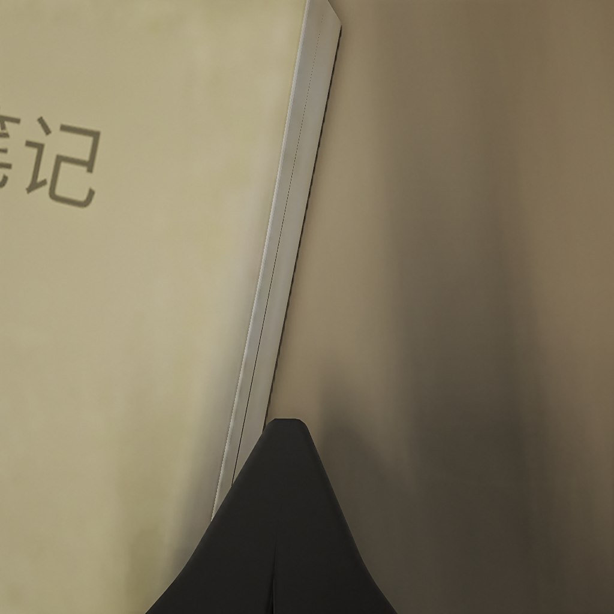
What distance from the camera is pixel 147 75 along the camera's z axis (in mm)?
119

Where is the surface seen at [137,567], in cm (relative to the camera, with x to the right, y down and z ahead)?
(-3.1, 4.8, 11.8)

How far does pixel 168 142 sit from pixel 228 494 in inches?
2.96

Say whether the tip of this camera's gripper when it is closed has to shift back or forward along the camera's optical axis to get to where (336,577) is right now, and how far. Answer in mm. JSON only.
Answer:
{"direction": "back", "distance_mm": 37}

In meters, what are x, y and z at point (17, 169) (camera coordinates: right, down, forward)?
(-0.060, -0.028, 0.131)

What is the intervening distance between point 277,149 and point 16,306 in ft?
0.208

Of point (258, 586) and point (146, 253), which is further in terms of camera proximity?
point (146, 253)

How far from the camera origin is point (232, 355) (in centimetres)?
11.3

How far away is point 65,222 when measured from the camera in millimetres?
126

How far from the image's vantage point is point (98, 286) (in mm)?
123

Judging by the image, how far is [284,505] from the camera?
6.2 centimetres

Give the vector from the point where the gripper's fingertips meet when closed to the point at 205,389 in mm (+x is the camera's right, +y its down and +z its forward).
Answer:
(-16, -5, 26)

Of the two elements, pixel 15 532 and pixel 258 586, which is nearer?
pixel 258 586

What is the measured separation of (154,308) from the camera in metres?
0.119

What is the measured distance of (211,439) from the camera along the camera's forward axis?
0.114m

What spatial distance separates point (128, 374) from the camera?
0.394 ft

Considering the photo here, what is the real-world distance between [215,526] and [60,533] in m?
0.080

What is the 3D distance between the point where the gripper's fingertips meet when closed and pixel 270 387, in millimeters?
40

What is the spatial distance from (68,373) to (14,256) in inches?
1.08

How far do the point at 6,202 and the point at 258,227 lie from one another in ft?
0.188

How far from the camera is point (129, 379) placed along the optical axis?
0.120 metres

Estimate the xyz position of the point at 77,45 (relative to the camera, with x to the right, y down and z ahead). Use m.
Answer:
(-0.045, -0.052, 0.125)

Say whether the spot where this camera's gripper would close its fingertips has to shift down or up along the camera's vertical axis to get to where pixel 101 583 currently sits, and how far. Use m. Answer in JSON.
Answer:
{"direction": "down", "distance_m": 0.032}

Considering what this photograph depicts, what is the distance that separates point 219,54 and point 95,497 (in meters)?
0.086

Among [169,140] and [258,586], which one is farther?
[169,140]
